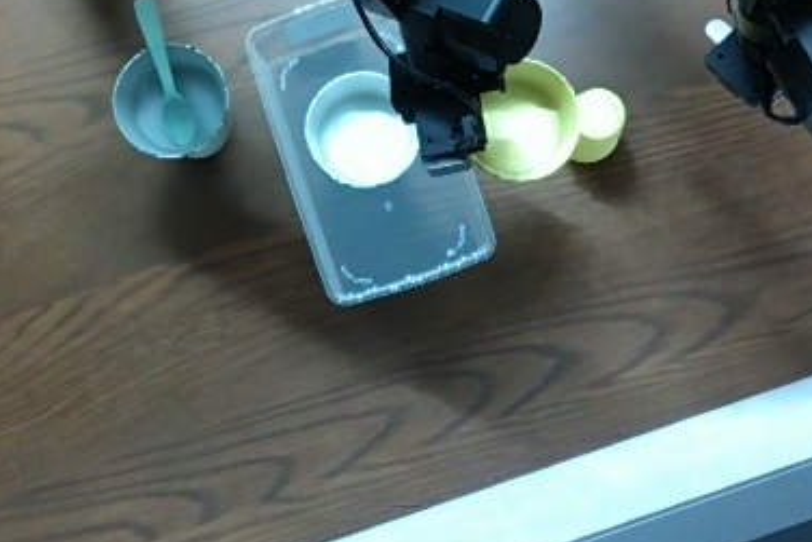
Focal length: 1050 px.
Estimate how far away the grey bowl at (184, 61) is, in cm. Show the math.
Real size ≈ 11.9 cm
Edges: (112, 100), (228, 100)
Apparent size = 228 − 112 = 116 px
Distance = focal length × real size ÷ apparent size = 1050 × 11.9 ÷ 116 = 107.7 cm
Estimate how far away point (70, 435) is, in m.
1.183
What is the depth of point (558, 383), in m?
1.175
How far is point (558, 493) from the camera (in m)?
1.005
